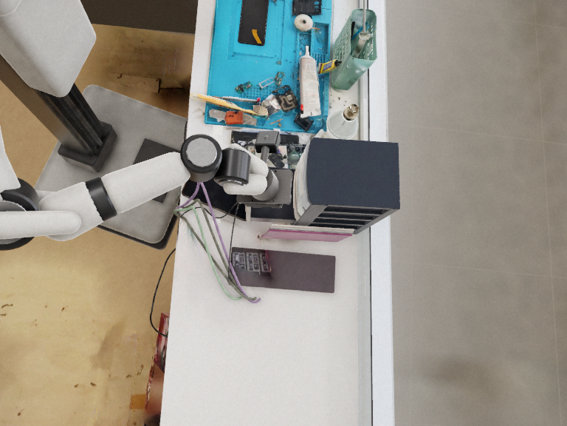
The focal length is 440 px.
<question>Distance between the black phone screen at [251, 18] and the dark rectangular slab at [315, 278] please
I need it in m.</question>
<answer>0.688 metres</answer>
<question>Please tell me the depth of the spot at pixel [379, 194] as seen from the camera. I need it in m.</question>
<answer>0.800 metres</answer>
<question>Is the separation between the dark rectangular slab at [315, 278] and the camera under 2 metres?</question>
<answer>yep</answer>
